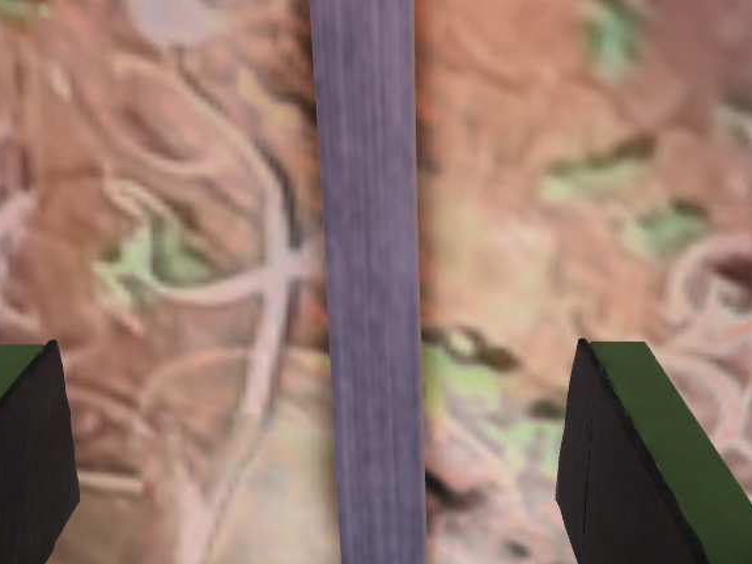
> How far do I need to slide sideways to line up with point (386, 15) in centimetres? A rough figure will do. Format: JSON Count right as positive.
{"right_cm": 1}
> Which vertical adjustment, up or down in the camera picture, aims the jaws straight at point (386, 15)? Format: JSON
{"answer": "up"}
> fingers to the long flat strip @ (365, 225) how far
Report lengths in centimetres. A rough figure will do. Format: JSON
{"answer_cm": 10}
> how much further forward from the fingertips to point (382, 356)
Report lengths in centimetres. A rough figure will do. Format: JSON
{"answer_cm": 10}
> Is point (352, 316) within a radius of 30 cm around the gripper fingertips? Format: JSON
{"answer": true}
